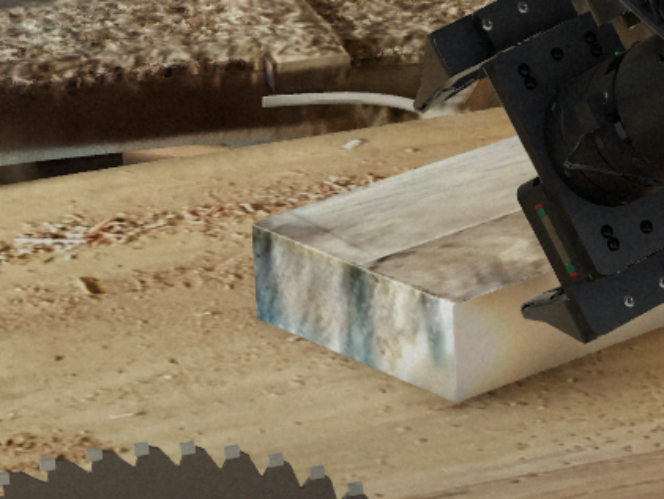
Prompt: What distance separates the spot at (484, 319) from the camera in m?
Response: 1.76 metres.

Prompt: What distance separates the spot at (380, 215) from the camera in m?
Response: 1.84 metres.

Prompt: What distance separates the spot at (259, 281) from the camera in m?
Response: 1.84 metres.

